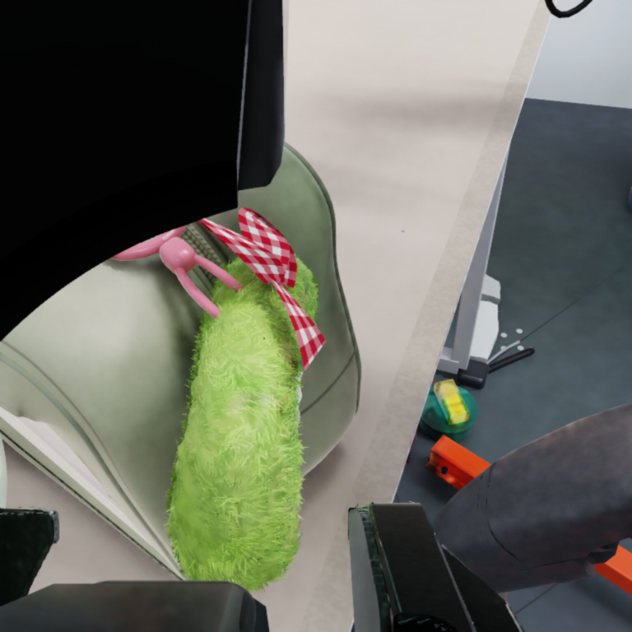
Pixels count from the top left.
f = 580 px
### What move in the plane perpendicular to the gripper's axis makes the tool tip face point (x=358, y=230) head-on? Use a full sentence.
The planar move that aligns the end effector with point (x=358, y=230) is 48 millimetres to the right and 68 millimetres up.

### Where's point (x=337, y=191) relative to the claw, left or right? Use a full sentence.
Aligning the TCP with point (x=337, y=191) requires a shift to the right.

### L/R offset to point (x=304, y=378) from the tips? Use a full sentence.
The lateral shift required before the jaws line up with point (x=304, y=378) is 17 millimetres to the right.

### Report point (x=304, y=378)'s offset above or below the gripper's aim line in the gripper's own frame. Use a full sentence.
In the tool frame, the up-or-down offset from the tool line to point (x=304, y=378) is 10 millimetres up.

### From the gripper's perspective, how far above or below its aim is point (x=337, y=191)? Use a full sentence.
The TCP, moving up or down in the tool frame to center on point (x=337, y=191), needs to go 97 millimetres up.

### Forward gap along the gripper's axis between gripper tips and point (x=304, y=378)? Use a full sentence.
Along the tool axis, point (x=304, y=378) sits beyond the tool tip by 80 millimetres.

